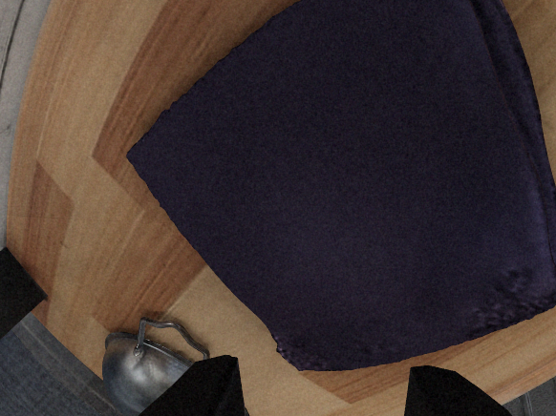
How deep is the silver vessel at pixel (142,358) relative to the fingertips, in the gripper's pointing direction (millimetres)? 60 mm
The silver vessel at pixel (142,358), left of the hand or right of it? left
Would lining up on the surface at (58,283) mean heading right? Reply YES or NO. NO
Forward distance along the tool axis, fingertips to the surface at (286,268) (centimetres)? 2 cm
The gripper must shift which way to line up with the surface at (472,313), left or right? right
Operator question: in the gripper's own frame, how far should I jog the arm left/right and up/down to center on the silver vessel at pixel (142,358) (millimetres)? 90 mm left, 31 mm down
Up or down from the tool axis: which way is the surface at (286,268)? up
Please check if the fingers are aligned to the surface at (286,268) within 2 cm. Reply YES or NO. NO
